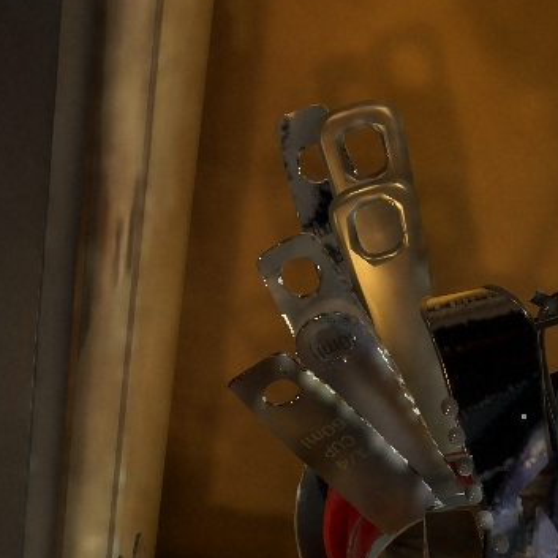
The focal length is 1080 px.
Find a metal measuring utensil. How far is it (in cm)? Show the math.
Location: (378, 114)
Edge pixels: (322, 158), (405, 142)
Apparent size = √((405 - 322)² + (158 - 142)²) = 85 px
Real size ≈ 2.0 cm
Depth = focal length × real size / apparent size = 1080 × 2.0 / 85 = 25.4 cm
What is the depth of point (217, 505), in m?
0.343
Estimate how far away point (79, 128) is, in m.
0.212
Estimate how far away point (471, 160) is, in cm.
30.6
